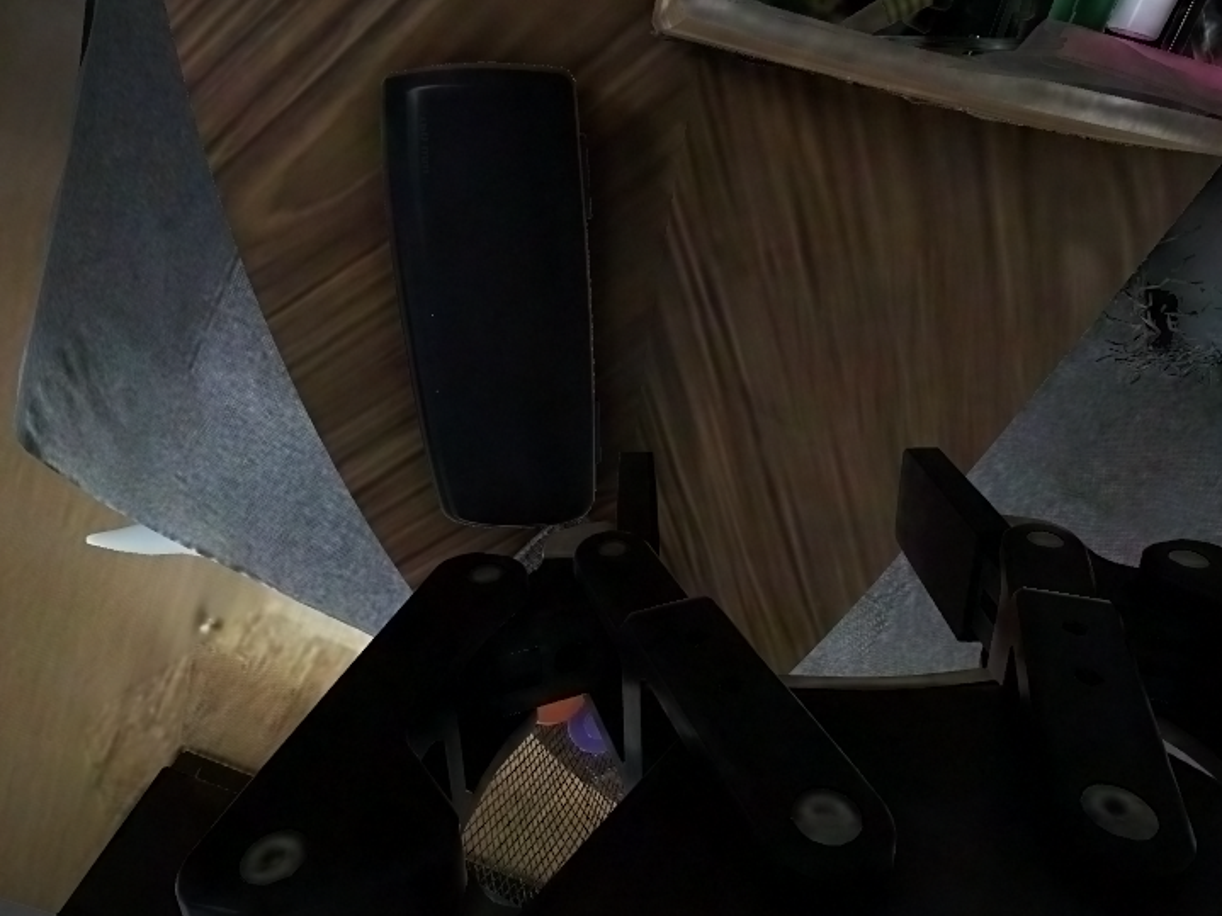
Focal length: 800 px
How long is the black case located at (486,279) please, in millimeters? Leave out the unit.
151
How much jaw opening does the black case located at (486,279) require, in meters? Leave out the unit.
0.063
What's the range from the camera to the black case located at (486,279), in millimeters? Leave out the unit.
251
